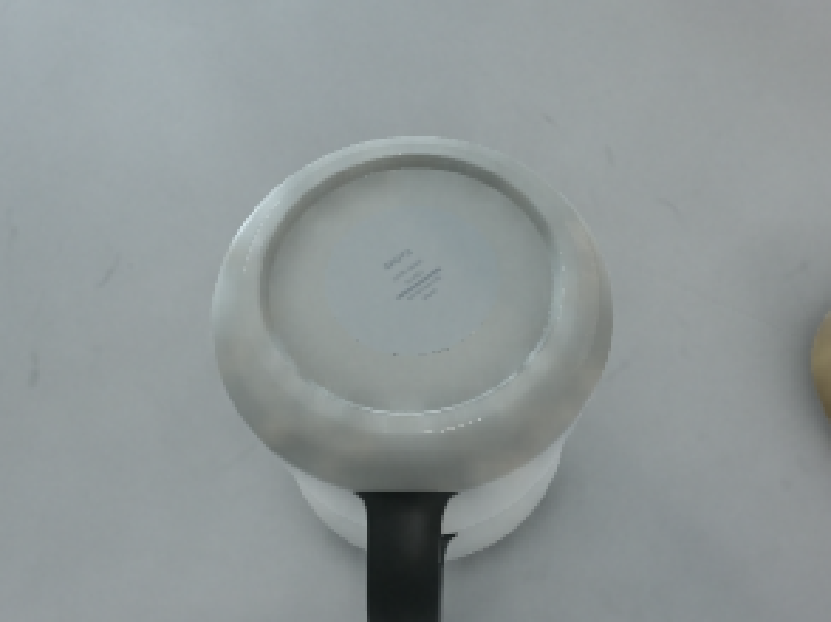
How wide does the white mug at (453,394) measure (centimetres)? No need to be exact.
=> 7 centimeters
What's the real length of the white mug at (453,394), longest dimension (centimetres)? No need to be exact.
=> 11 centimeters
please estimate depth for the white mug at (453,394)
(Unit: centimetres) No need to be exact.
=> 12 centimeters
